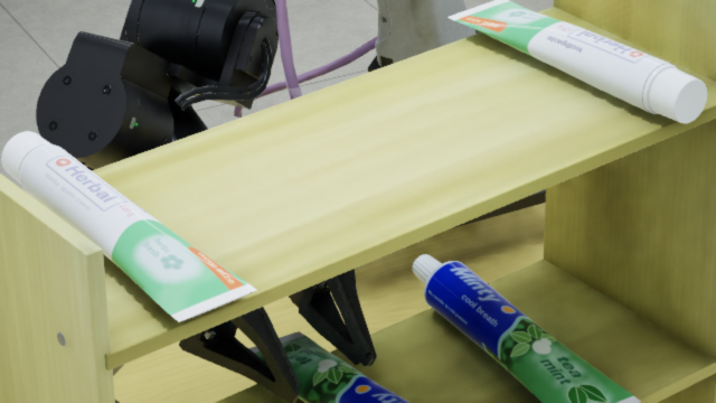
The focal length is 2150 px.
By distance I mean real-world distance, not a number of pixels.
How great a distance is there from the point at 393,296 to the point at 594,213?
374 mm

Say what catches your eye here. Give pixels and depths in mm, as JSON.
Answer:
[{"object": "toothpaste tube", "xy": [498, 317], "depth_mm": 1238}]

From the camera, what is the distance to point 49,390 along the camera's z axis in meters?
0.994

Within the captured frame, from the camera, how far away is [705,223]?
121.6cm

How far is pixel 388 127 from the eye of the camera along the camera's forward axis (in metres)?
1.131

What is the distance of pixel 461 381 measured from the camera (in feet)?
4.040

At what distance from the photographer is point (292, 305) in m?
1.633

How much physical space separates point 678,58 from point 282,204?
264 mm

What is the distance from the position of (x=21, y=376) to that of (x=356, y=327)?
252 mm

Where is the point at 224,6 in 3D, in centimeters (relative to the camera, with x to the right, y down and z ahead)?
(-7.8, -11.3, 124.4)

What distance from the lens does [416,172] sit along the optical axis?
1.087 metres

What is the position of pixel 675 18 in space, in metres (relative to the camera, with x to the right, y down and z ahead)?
(0.175, -0.101, 1.182)

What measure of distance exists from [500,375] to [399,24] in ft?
1.248

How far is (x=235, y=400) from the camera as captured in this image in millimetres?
1218

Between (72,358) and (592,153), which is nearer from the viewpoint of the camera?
(72,358)

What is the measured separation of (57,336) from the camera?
38.01 inches

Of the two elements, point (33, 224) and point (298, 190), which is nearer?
point (33, 224)

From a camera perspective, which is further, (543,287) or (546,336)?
(543,287)
